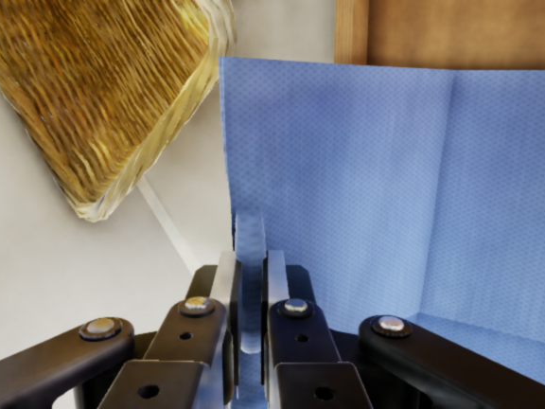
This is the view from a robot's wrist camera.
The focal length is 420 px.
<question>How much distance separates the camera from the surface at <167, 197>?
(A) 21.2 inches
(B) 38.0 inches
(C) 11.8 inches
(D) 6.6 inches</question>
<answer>C</answer>
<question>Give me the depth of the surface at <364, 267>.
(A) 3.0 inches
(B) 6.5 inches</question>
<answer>B</answer>
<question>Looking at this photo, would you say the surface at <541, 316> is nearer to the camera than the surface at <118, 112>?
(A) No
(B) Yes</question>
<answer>B</answer>
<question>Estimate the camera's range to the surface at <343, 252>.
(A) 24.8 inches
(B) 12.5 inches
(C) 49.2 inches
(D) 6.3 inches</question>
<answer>D</answer>
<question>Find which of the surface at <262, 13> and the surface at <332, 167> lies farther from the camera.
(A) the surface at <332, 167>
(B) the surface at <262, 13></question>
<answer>B</answer>
